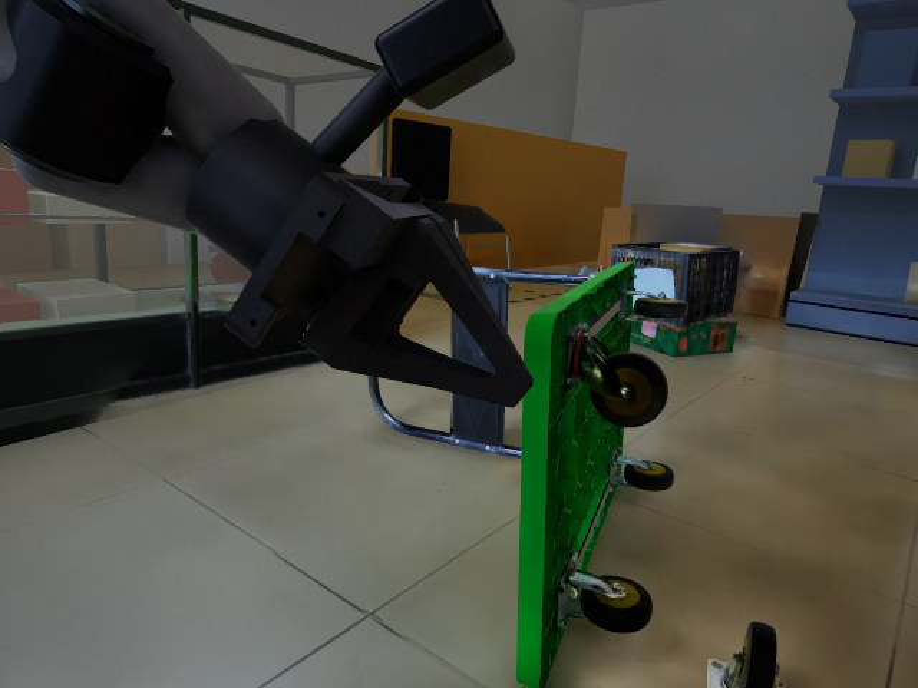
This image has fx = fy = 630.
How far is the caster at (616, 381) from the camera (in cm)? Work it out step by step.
Real size: about 13.1 cm
Edge pixels: (566, 353), (662, 408)
Size in the image = sqrt((662 - 566)^2 + (408 - 353)^2) = 111 px
Depth = focal length * real size / size in the image = 630 * 13.1 / 111 = 74.4 cm
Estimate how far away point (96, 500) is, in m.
1.171
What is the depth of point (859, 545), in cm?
118.0
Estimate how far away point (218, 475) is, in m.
1.299
